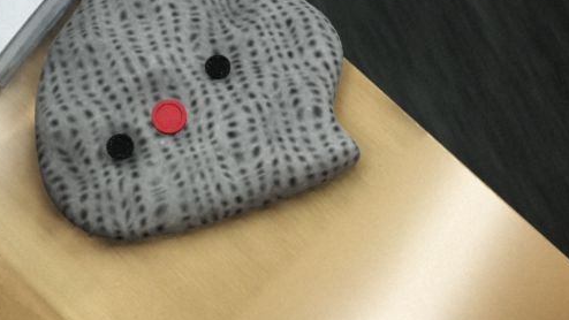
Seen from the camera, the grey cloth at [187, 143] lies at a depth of 0.589 metres.
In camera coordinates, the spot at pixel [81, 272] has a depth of 0.588 metres.
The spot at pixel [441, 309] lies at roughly 0.593 metres from the camera.
